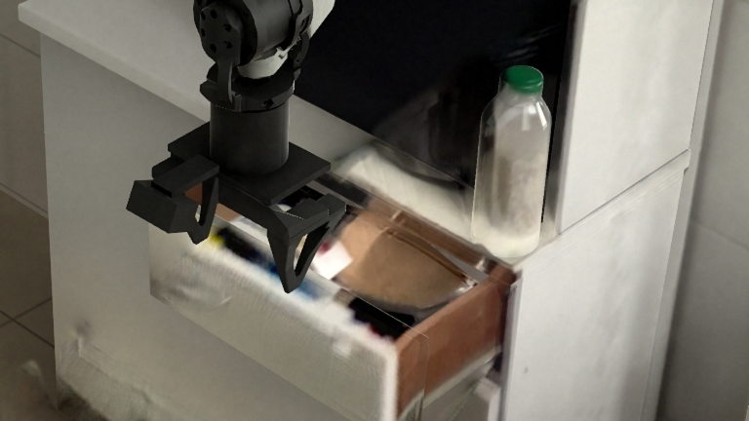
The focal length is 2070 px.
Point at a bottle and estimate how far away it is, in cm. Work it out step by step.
Location: (521, 114)
Edge pixels: (501, 257), (522, 65)
Apparent size = sqrt((522 - 501)^2 + (257 - 65)^2) = 193 px
Real size ≈ 21.8 cm
Distance = focal length * real size / apparent size = 2070 * 21.8 / 193 = 233.8 cm
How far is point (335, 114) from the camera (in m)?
2.468
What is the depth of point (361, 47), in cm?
238.7
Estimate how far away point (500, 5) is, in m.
2.211
